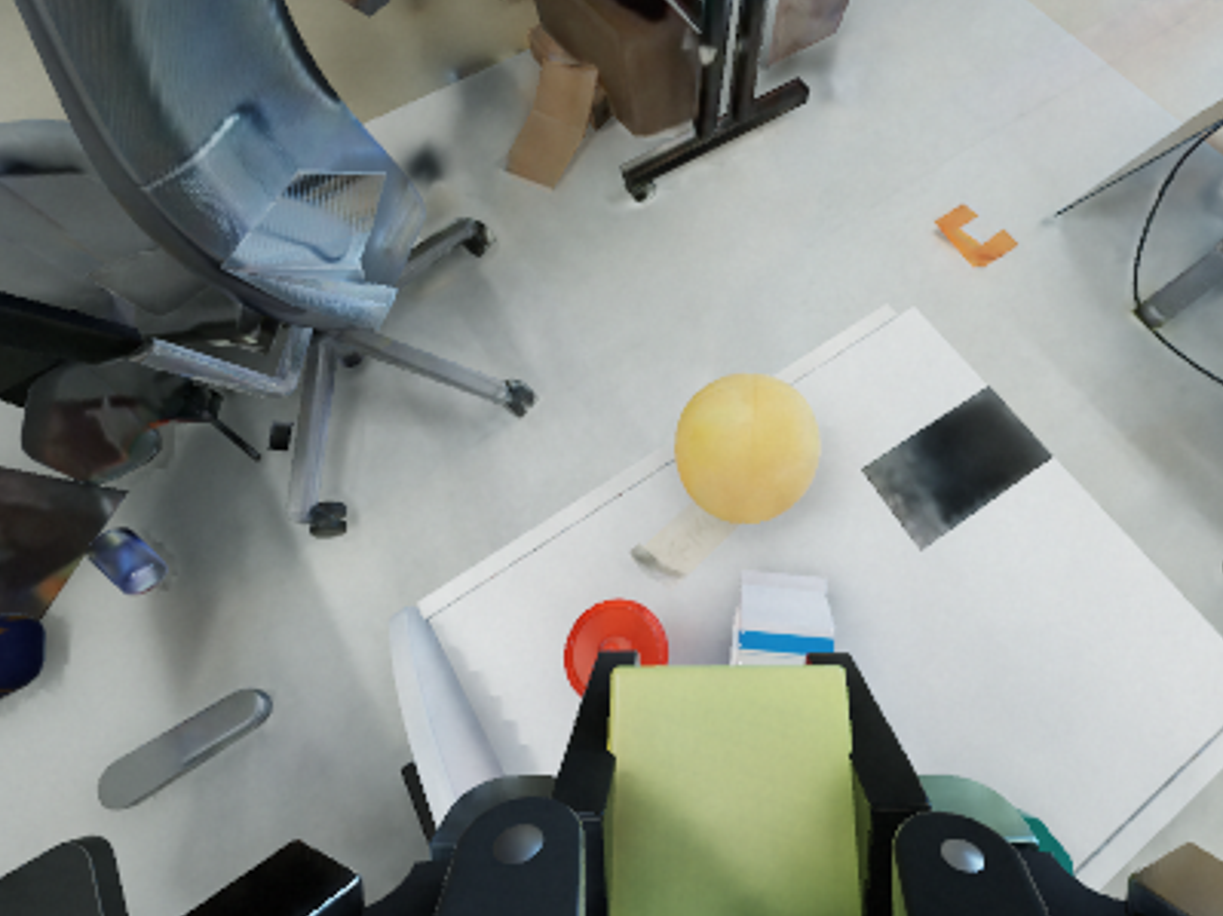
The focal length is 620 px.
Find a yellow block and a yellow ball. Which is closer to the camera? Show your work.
Yellow block: at (746, 804), depth: about 7.3 cm
Yellow ball: at (743, 467), depth: about 25.3 cm
Depths: 7.3 < 25.3
Answer: yellow block
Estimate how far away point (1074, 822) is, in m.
0.26
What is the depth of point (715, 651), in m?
0.28
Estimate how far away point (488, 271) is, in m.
1.33
